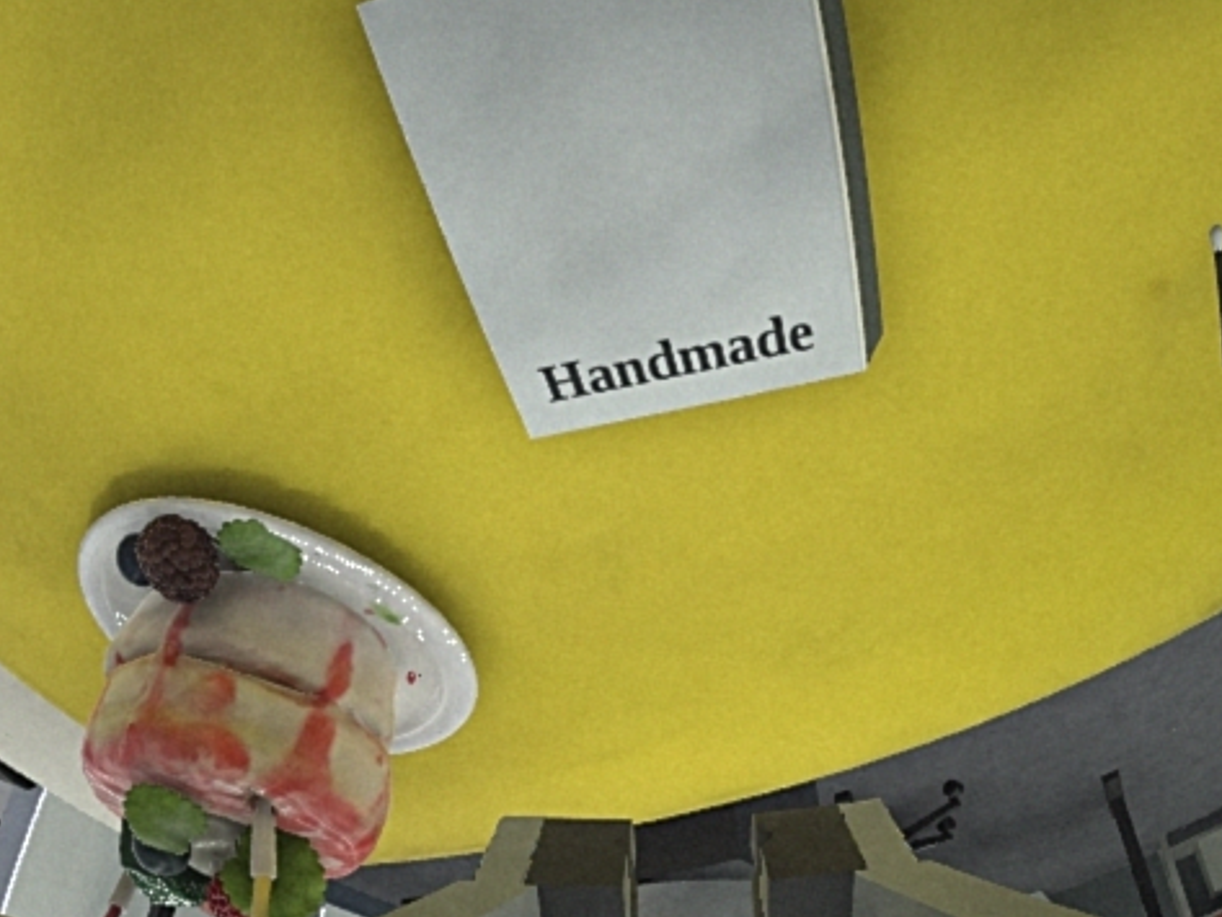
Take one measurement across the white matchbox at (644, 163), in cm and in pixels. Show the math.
True size ≈ 6.9 cm
Edge pixels: (434, 206), (859, 121)
Size in the image = √((859 - 434)² + (206 - 121)²) = 433 px
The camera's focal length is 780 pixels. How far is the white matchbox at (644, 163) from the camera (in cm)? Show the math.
Depth = focal length · true size / size in the image = 780 · 6.9 / 433 = 12.4 cm
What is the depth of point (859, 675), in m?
0.225
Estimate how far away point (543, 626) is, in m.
0.204
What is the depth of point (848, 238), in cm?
12.6
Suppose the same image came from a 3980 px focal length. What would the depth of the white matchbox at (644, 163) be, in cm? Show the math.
Depth = focal length · true size / size in the image = 3980 · 6.9 / 433 = 63.4 cm
